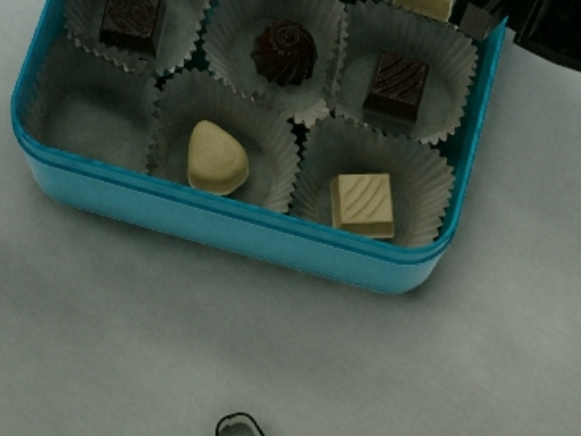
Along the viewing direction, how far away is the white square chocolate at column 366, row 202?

approximately 0.502 m

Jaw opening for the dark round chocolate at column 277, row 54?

approximately 0.030 m

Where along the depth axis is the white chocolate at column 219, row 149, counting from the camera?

approximately 0.497 m

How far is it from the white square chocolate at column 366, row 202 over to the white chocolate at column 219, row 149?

approximately 0.067 m

